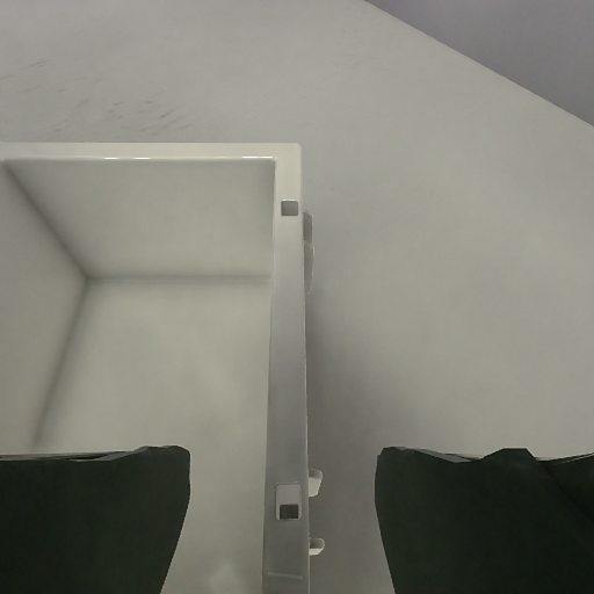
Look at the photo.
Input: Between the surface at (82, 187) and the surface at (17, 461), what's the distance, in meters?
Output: 0.152
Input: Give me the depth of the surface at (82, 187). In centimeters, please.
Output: 16.7
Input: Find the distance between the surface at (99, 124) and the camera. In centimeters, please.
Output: 29.2
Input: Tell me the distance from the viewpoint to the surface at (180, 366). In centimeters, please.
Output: 19.3
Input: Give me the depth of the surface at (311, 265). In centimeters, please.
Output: 15.4
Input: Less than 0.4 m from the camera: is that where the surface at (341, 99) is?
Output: yes
